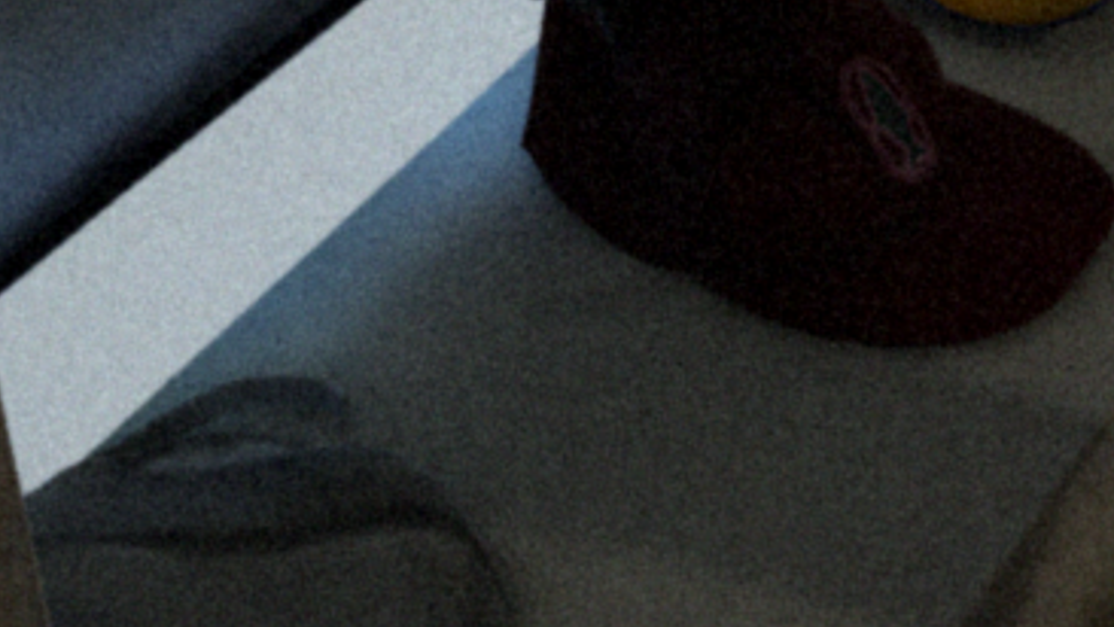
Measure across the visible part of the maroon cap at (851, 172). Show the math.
Physical span ≈ 25.6 cm
Opposite edges: (542, 18), (1071, 282)
Apparent span = √((1071 - 542)² + (282 - 18)²) = 591 px
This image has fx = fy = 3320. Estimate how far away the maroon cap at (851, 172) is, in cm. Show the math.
Distance from the camera = focal length × physical span / apparent span = 3320 × 25.6 / 591 = 143.8 cm
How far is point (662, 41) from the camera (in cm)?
137.8
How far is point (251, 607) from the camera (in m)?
1.160
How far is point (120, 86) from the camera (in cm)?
134.6
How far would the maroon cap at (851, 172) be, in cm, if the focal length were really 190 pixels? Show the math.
Distance from the camera = focal length × physical span / apparent span = 190 × 25.6 / 591 = 8.2 cm
